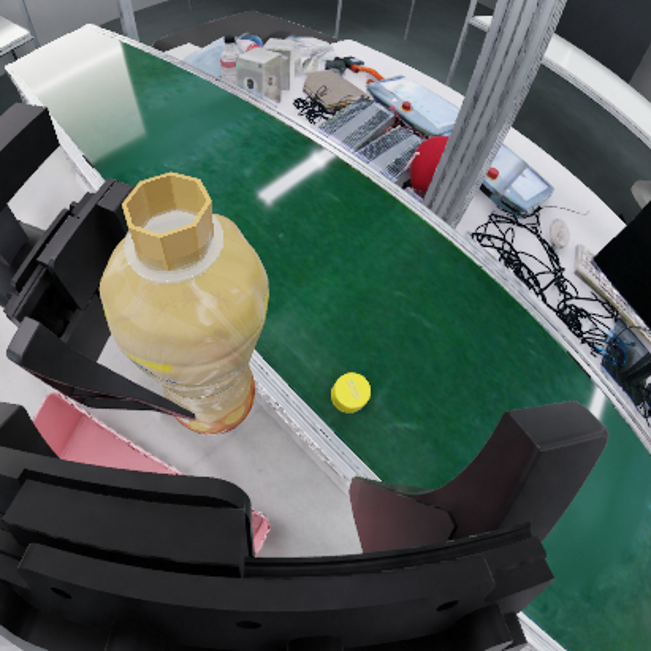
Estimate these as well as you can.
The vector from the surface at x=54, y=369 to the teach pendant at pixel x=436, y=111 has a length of 104.1 cm.
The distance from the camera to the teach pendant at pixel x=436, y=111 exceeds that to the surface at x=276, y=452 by 38.1 cm.
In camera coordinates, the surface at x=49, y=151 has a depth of 12.8 cm.
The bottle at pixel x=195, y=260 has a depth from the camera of 10.3 cm.
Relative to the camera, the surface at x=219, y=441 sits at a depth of 47.6 cm.
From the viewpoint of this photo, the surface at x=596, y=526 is 28.8 cm away.
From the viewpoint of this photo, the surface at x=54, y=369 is 13.6 cm away.
